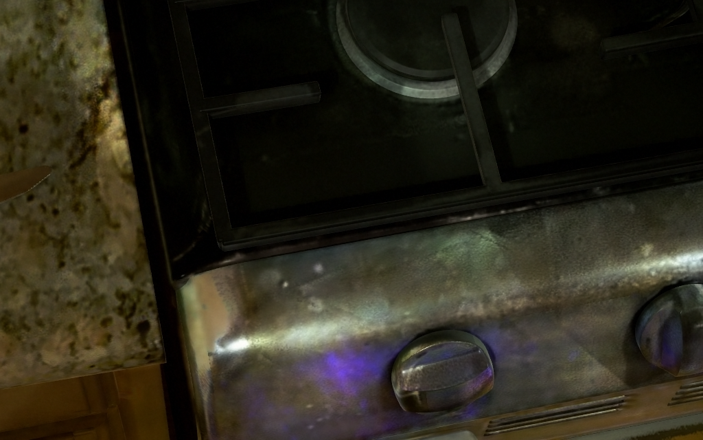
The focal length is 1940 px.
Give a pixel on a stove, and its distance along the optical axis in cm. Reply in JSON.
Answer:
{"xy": [395, 214], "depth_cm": 95.4}

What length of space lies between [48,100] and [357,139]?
163mm

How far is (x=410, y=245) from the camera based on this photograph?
958mm

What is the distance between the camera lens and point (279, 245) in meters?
0.96

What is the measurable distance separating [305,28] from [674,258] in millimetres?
237

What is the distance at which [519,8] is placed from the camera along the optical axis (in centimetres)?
105.8

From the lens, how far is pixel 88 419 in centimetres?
117.0

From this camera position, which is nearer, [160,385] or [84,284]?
[84,284]

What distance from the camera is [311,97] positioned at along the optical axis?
0.98 metres

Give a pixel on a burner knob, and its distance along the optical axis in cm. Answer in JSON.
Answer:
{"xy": [449, 374], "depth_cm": 94.8}

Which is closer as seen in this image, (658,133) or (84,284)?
(84,284)

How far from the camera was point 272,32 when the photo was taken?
1.04m

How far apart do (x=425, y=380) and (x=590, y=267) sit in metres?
0.10

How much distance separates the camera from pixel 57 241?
96.9 cm

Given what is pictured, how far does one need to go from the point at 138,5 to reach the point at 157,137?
0.08 metres

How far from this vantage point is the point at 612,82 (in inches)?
41.09

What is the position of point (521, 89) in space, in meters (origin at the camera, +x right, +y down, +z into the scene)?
(0.091, -0.070, 1.039)

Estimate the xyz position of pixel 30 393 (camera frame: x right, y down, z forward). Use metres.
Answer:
(-0.176, 0.095, 1.059)

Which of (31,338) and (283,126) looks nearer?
(31,338)
